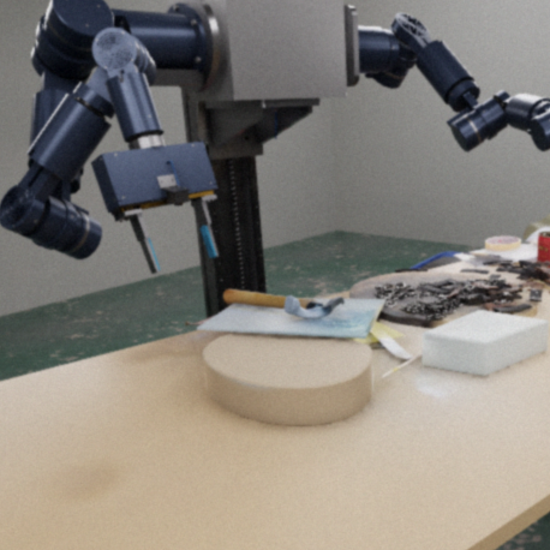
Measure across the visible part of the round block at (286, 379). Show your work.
Real span ≈ 21.1 cm
Endpoints: (205, 376), (373, 384)
Span in the image = √((373 - 205)² + (384 - 376)²) = 168 px
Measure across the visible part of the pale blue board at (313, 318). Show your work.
Real span ≈ 25.3 cm
Endpoints: (210, 318), (377, 318)
Span in the image = 377 - 210 = 167 px
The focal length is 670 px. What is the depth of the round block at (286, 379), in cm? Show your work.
Distance from the camera = focal length × real span / span in the image = 670 × 21.1 / 168 = 84.1 cm
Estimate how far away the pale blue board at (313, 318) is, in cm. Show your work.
Distance from the camera = focal length × real span / span in the image = 670 × 25.3 / 167 = 101.5 cm
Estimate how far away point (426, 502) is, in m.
0.632
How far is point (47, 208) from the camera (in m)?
1.022
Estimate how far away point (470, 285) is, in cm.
120.7
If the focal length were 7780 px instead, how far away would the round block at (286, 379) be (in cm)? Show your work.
Distance from the camera = focal length × real span / span in the image = 7780 × 21.1 / 168 = 977.1 cm
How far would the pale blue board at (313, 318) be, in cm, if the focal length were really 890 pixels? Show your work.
Distance from the camera = focal length × real span / span in the image = 890 × 25.3 / 167 = 134.8 cm
